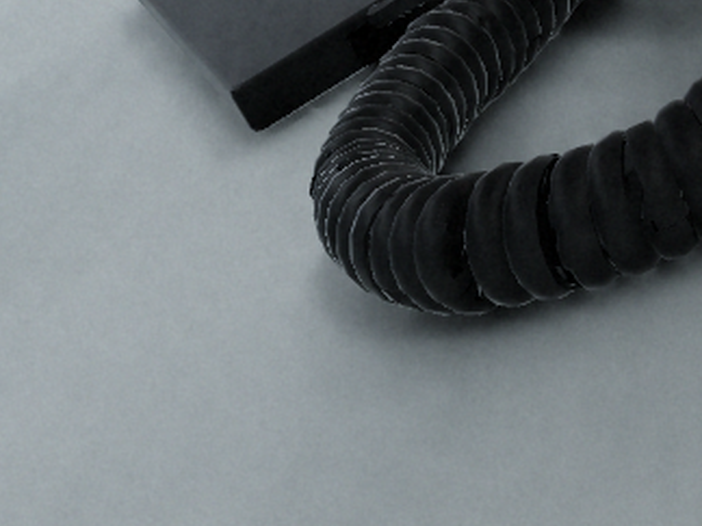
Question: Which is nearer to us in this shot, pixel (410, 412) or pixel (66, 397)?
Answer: pixel (410, 412)

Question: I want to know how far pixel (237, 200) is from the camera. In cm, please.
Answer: 36.3 centimeters

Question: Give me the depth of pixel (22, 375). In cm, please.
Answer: 34.1 centimeters

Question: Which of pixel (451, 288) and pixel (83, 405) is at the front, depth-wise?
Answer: pixel (451, 288)

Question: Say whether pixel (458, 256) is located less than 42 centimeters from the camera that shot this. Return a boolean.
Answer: true

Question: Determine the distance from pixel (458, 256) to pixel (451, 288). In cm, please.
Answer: 0.4 centimeters

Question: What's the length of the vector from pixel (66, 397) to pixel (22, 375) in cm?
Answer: 2.2 centimeters

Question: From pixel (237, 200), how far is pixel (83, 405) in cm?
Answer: 6.0 centimeters

